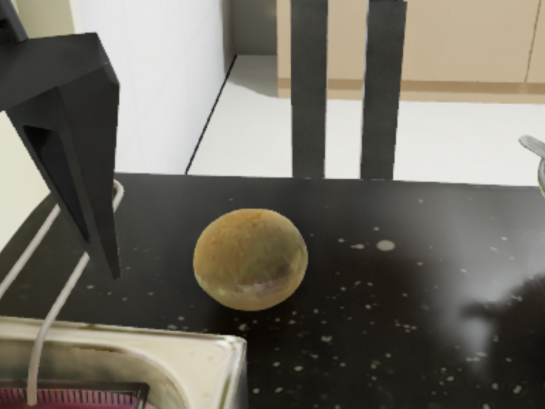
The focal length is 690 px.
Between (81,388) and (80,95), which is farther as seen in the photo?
(81,388)

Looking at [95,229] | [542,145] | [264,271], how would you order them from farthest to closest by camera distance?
[542,145], [264,271], [95,229]

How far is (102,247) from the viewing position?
0.770 feet

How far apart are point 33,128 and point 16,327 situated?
9.1cm

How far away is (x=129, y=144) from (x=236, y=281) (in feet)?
4.394

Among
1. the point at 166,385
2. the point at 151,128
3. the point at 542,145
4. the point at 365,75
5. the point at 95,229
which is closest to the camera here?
the point at 95,229

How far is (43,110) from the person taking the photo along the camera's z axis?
8.48 inches

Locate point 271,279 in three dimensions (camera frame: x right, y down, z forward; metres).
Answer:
(0.000, 0.050, 0.458)

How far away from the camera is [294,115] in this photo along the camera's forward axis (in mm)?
903

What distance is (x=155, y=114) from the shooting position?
77.32 inches

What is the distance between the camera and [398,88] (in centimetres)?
86.9

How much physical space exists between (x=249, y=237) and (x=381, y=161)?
49.9 centimetres

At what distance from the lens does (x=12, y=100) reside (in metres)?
0.190

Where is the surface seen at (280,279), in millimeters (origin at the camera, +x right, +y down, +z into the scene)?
(5, 50, 461)

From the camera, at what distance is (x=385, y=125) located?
0.897 metres

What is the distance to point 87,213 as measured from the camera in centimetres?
23.0

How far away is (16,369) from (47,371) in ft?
0.044

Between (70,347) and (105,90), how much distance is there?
4.78 inches

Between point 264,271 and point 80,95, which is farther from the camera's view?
point 264,271

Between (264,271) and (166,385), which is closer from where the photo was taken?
(166,385)

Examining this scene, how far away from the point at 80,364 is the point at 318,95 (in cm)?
65.2

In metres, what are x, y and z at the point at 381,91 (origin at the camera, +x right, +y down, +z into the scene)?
(0.139, -0.144, 0.873)

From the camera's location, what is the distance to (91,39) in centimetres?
20.2
